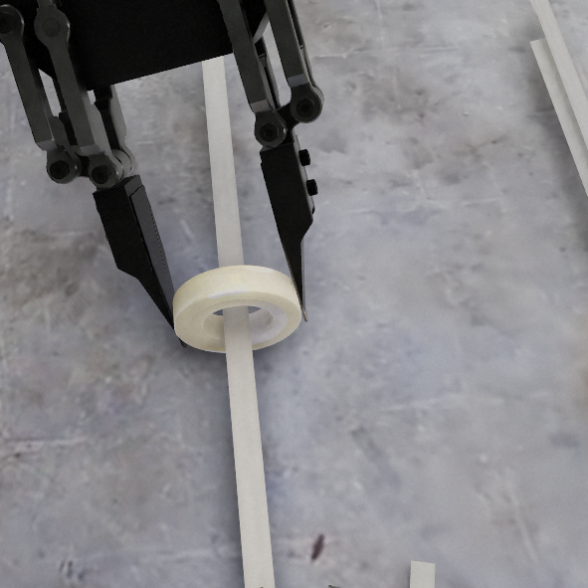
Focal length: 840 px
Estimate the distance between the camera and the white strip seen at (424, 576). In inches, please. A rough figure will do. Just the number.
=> 10
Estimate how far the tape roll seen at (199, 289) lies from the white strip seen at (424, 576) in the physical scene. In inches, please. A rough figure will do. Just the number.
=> 5
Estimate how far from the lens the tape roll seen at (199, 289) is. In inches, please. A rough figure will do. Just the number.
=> 11
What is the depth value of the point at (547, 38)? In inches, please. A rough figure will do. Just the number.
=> 14
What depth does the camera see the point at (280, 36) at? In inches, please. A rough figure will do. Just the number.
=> 9
